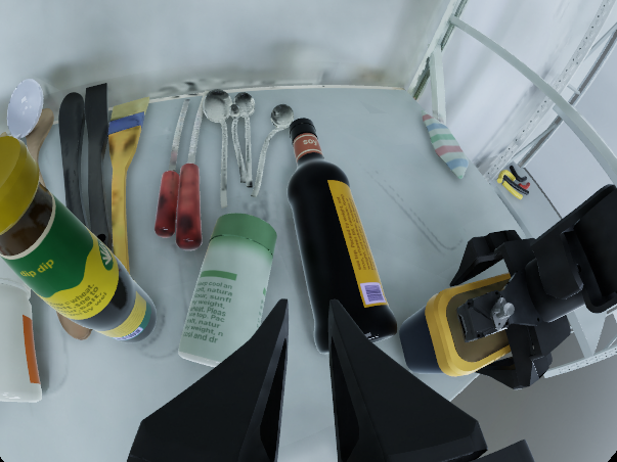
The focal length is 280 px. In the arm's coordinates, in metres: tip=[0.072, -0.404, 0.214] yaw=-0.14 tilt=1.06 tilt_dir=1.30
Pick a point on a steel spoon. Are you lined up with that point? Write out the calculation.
Steel spoon: pixel (279, 111)
Going straight down, the gripper lands at: (272, 346)
Offset right in the picture ~ -0.014 m (measured parallel to the ground, though from here the point appears right of the landing spot)
Offset up in the picture ~ 0.300 m
Picture right, in the arm's axes = (cos(yaw), sin(yaw)) = (cos(-0.14), sin(-0.14)) = (0.990, -0.140)
Picture up, in the arm's axes = (-sin(yaw), cos(yaw)) = (0.140, 0.990)
Move = offset right * picture right + offset up * picture up = -0.014 * (0.990, -0.140) + 0.300 * (0.140, 0.990) = (0.028, 0.299) m
New position = tip + move = (0.072, -0.404) + (0.028, 0.299) = (0.100, -0.105) m
Distance to move = sqrt(0.028**2 + 0.299**2) = 0.300 m
Lined up (within 0.02 m)? 0.300 >= 0.02, so no
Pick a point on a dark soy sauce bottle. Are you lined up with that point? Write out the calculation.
Dark soy sauce bottle: pixel (336, 256)
Going straight down, the gripper lands at: (272, 346)
Offset right in the picture ~ 0.038 m
Offset up in the picture ~ 0.062 m
Picture right, in the arm's axes = (cos(yaw), sin(yaw)) = (cos(-0.14), sin(-0.14)) = (0.990, -0.140)
Picture up, in the arm's axes = (-sin(yaw), cos(yaw)) = (0.140, 0.990)
Move = offset right * picture right + offset up * picture up = 0.038 * (0.990, -0.140) + 0.062 * (0.140, 0.990) = (0.046, 0.056) m
New position = tip + move = (0.072, -0.404) + (0.046, 0.056) = (0.118, -0.348) m
Distance to move = sqrt(0.046**2 + 0.056**2) = 0.072 m
Lined up (within 0.02 m)? 0.072 >= 0.02, so no
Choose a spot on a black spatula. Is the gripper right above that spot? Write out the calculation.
Black spatula: pixel (100, 123)
Going straight down, the gripper lands at: (272, 346)
Offset right in the picture ~ -0.249 m
Offset up in the picture ~ 0.217 m
Picture right, in the arm's axes = (cos(yaw), sin(yaw)) = (cos(-0.14), sin(-0.14)) = (0.990, -0.140)
Picture up, in the arm's axes = (-sin(yaw), cos(yaw)) = (0.140, 0.990)
Move = offset right * picture right + offset up * picture up = -0.249 * (0.990, -0.140) + 0.217 * (0.140, 0.990) = (-0.216, 0.250) m
New position = tip + move = (0.072, -0.404) + (-0.216, 0.250) = (-0.144, -0.154) m
Distance to move = sqrt((-0.216)**2 + 0.250**2) = 0.330 m
Lined up (within 0.02 m)? 0.330 >= 0.02, so no
